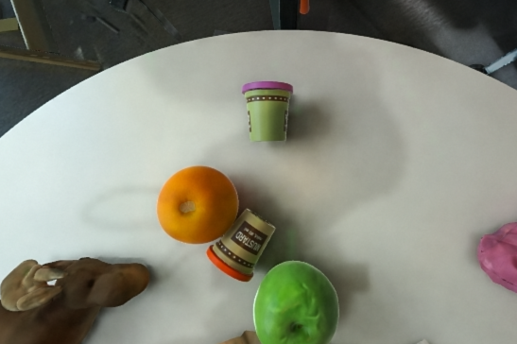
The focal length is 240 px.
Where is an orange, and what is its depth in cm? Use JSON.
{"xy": [182, 212], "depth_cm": 21.3}
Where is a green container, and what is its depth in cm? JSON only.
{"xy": [268, 111], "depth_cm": 23.3}
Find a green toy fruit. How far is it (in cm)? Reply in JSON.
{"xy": [308, 300], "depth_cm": 19.7}
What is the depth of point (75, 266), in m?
0.238
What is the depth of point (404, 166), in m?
0.266
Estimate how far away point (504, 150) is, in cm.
26.2
